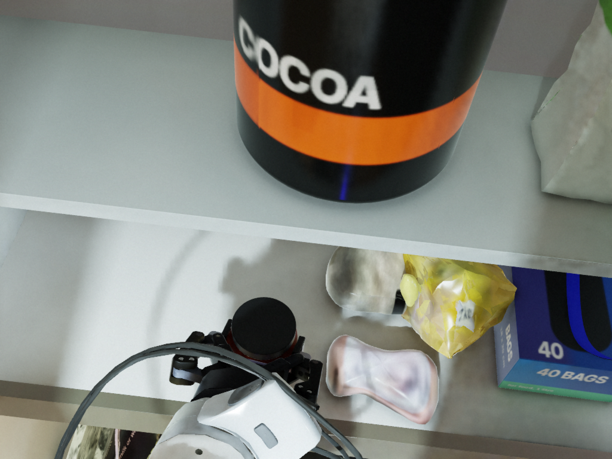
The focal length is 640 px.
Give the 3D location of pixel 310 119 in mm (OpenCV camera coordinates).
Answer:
(3, -77, 448)

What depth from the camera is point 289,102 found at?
0.45 metres

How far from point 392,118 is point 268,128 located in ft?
0.32

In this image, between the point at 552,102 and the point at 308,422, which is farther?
the point at 552,102

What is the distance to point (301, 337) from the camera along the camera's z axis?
26.82 inches

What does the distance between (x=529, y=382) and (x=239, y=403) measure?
0.41m

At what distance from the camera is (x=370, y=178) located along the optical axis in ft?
1.59

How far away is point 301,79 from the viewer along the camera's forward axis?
425 millimetres

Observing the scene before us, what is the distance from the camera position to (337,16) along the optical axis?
1.238ft

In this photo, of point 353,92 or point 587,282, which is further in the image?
point 587,282

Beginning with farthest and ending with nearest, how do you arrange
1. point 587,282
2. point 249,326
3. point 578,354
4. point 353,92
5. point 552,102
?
point 587,282, point 578,354, point 249,326, point 552,102, point 353,92

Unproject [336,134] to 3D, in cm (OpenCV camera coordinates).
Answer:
(2.1, -6.7, 45.1)

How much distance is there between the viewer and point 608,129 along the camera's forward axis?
1.573 feet

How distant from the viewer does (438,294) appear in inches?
28.88

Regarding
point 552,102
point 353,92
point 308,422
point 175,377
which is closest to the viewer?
point 353,92

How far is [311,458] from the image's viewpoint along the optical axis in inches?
40.23

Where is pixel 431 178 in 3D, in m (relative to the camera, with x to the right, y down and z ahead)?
(0.103, -0.041, 0.525)

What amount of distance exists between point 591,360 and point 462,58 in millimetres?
444

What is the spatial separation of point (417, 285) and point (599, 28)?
370 millimetres

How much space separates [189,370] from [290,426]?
0.15 metres

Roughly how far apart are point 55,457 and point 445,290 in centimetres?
43.6

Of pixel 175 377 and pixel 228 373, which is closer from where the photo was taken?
pixel 228 373

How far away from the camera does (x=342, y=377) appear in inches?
28.51
